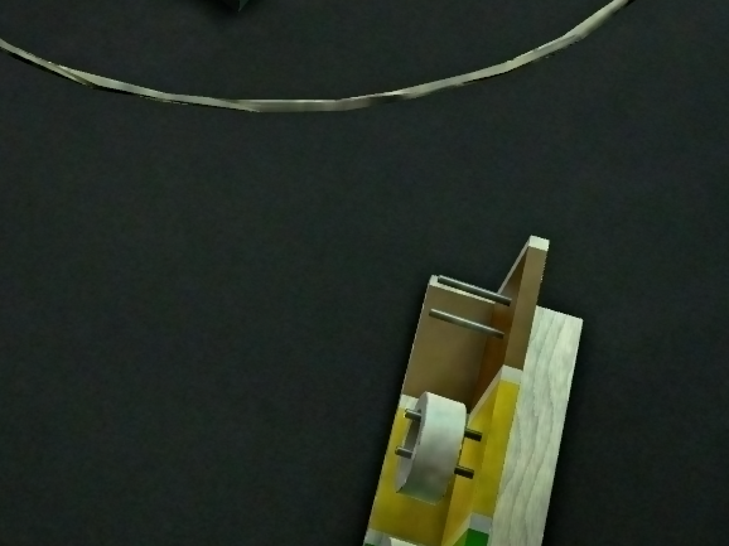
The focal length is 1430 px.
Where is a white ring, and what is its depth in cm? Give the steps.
Location: (440, 458)
Endpoints: (414, 497), (447, 398)
Span in the image = sqrt((447 - 414)**2 + (497 - 398)**2) = 104 px
Physical span ~ 3.9 cm
Depth = focal length * physical span / span in the image = 1430 * 3.9 / 104 = 53.6 cm
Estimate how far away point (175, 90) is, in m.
0.683
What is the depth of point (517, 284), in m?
0.578
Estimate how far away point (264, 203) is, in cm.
65.8
